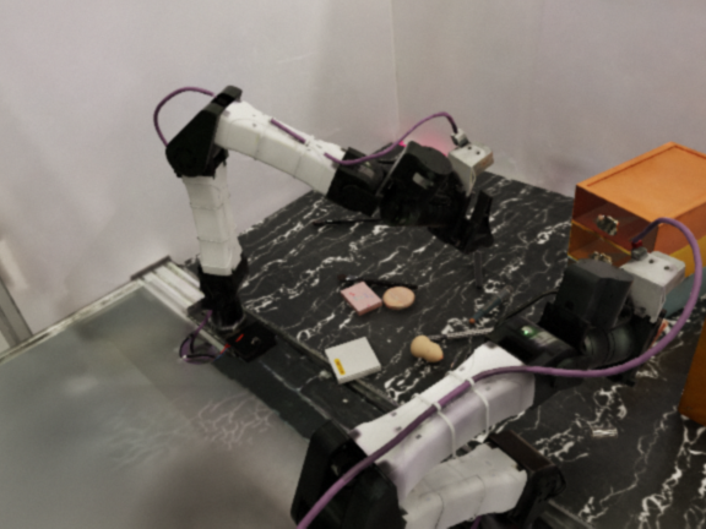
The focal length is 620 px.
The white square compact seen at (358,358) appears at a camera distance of 106.5 centimeters.
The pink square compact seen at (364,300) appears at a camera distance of 118.7 centimeters.
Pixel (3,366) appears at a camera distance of 116.6 centimeters.
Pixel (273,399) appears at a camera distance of 102.8 centimeters.
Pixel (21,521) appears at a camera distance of 89.5 centimeters.
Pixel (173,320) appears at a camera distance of 122.1 centimeters.
